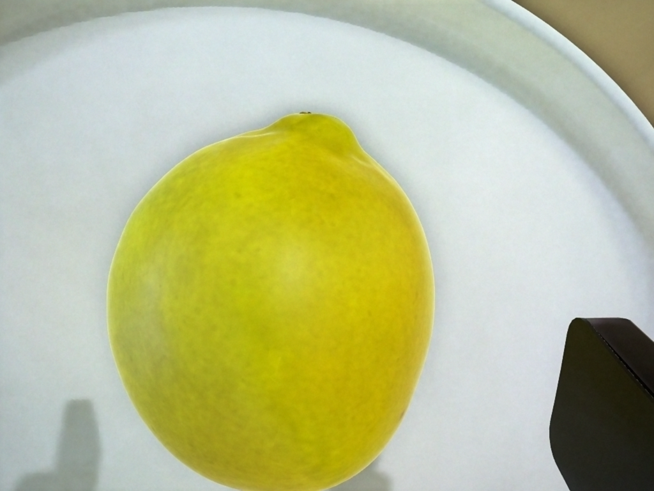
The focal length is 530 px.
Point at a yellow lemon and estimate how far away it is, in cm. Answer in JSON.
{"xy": [278, 264], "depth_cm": 8.3}
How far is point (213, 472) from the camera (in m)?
0.095
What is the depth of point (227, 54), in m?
0.126
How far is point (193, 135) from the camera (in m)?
0.133
